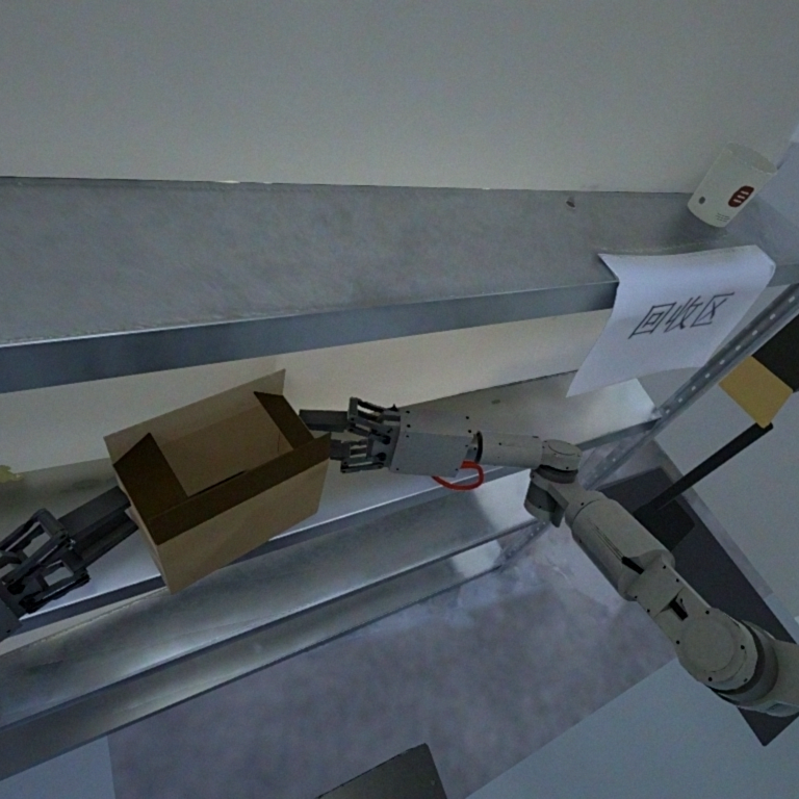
Camera-to-white paper cup at (721,192) range in mm? Leave out the unit.
Answer: 656
How wide is the white paper cup at (721,192), so I know how far to open the claw in mm? Leave out the unit.
Answer: 62
